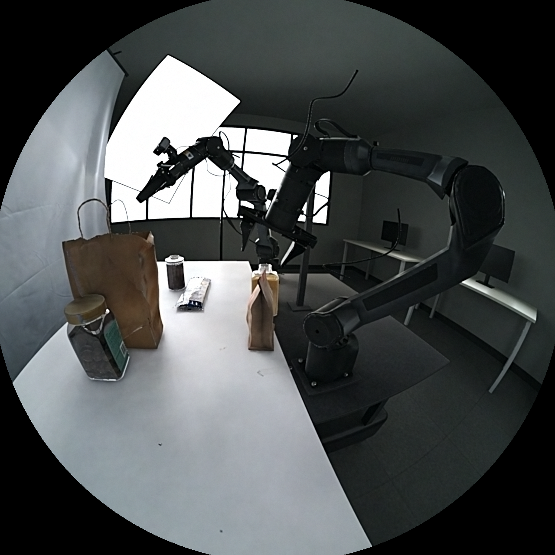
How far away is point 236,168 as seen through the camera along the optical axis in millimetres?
530

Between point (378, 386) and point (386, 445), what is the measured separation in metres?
0.847

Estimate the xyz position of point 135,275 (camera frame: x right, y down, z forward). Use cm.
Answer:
(-29.6, -0.3, 33.6)

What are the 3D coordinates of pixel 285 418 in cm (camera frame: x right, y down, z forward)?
(1.2, 22.8, 26.3)

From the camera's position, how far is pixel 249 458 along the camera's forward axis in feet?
0.613

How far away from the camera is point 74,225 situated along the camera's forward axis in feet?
1.763

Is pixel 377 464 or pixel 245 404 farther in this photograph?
pixel 377 464

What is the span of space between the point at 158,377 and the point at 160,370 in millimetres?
20

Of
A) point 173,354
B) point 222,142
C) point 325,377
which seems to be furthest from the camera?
point 222,142

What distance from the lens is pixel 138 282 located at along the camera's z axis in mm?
343

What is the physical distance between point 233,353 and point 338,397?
24.5 cm

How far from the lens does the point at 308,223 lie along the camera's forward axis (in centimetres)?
56.7

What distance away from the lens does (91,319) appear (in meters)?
0.218

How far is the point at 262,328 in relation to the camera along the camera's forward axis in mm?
429

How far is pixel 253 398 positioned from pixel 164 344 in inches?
10.09

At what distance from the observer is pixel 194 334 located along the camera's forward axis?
0.460 metres
